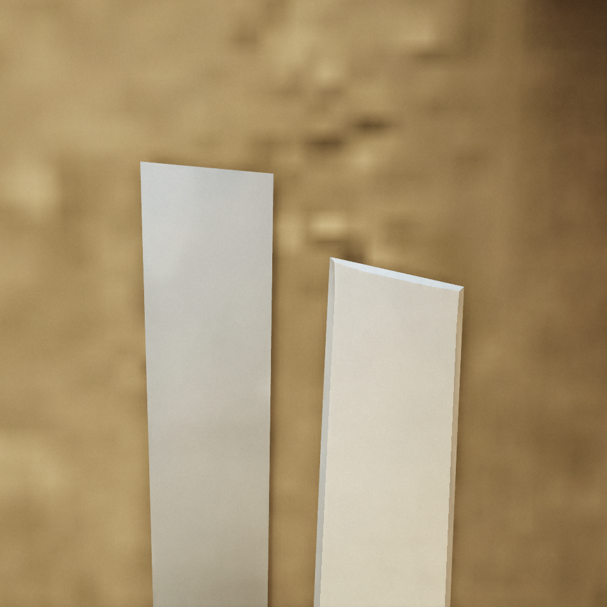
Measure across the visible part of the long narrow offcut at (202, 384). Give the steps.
Physical span ≈ 2.4 cm
Opposite edges: (146, 384), (270, 384)
Span in pixels = 270 - 146 = 124 px
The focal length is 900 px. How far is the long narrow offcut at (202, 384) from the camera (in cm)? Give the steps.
Depth = focal length · physical span / span in pixels = 900 · 2.4 / 124 = 17.4 cm
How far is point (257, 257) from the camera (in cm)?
16.8
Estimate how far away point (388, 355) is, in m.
0.172
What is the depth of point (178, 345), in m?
0.172
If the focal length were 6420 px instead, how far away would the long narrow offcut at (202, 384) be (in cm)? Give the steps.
Depth = focal length · physical span / span in pixels = 6420 · 2.4 / 124 = 124.3 cm
